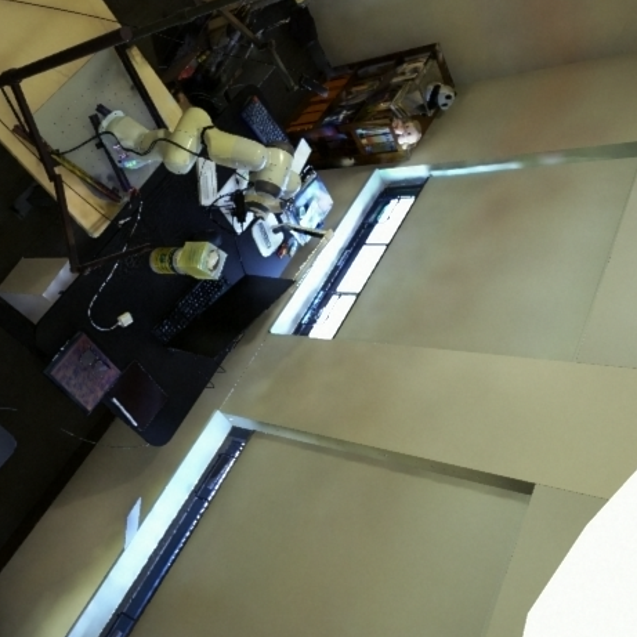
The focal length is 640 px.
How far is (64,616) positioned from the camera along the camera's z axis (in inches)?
99.61

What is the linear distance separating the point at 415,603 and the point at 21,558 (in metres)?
1.86

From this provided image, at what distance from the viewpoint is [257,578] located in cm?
231.5

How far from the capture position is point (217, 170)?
2903 millimetres

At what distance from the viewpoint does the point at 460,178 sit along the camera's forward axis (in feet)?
11.31

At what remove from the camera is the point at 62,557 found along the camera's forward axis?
2764mm

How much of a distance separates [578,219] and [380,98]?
1.60m

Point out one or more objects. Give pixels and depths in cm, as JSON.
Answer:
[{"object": "white desk lamp", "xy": [277, 230], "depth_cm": 315.1}, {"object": "tablet", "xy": [141, 401], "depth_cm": 265.8}, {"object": "black monitor", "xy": [207, 335], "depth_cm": 259.3}, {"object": "toy panda", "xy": [441, 98], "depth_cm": 365.8}, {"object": "keyboard", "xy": [261, 126], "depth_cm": 304.3}, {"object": "book", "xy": [90, 395], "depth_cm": 243.4}]

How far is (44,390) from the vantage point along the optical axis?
310.7 centimetres

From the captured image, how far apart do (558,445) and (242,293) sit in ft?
4.67

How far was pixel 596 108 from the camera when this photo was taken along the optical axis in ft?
10.51

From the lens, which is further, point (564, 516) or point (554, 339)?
point (554, 339)

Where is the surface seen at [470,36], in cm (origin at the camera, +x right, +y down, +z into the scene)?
(90.4, -167.7, 377.1)

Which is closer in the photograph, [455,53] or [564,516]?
[564,516]

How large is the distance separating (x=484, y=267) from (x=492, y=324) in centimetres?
36.1

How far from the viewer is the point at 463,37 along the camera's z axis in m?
3.80

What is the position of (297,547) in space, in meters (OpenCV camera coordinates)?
(-0.075, 0.826, 2.325)

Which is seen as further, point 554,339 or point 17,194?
point 17,194
